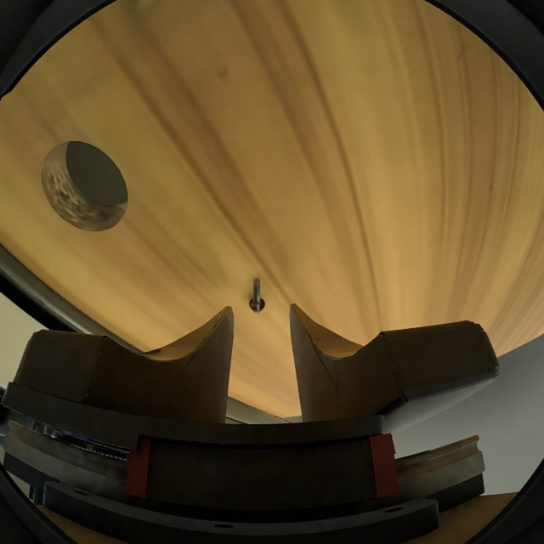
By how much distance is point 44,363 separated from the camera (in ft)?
0.098

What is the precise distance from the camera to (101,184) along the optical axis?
263 mm

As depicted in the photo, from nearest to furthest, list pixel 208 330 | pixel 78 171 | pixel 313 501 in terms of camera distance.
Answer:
pixel 313 501
pixel 208 330
pixel 78 171

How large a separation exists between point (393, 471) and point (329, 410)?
0.138 ft

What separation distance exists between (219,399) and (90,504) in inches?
3.65

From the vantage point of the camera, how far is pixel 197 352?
8.0 centimetres

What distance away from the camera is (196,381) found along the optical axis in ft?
0.252

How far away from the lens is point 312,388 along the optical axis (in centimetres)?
8.5

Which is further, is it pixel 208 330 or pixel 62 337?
pixel 208 330

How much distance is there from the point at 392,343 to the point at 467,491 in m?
0.027

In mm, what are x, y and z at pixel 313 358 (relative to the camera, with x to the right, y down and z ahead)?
(13, 28, 82)

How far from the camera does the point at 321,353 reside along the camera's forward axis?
0.070 m

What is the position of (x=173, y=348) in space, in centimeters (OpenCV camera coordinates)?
(-3.1, 2.5, 7.9)

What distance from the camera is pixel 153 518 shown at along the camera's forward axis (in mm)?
19

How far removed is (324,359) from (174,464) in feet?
0.167

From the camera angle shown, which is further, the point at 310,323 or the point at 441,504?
the point at 310,323

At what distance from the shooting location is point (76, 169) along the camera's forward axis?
22.6cm
